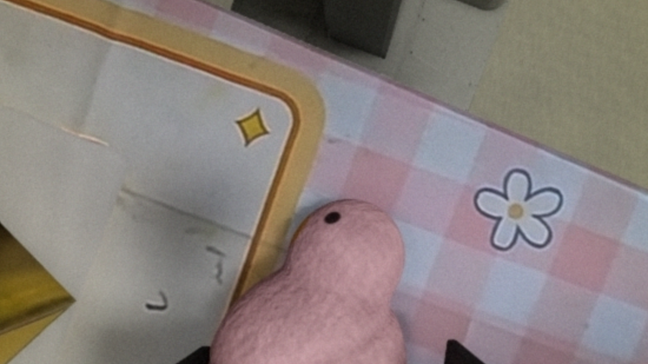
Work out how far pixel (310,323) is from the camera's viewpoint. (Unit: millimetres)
Approximately 85 mm.
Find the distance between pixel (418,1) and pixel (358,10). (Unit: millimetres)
Approximately 197 mm.
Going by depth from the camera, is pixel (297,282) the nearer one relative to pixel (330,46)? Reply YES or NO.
YES.
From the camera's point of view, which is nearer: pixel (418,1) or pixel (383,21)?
Pixel (383,21).
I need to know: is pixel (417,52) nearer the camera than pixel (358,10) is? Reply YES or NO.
NO.
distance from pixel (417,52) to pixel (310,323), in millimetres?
Approximately 617 mm.
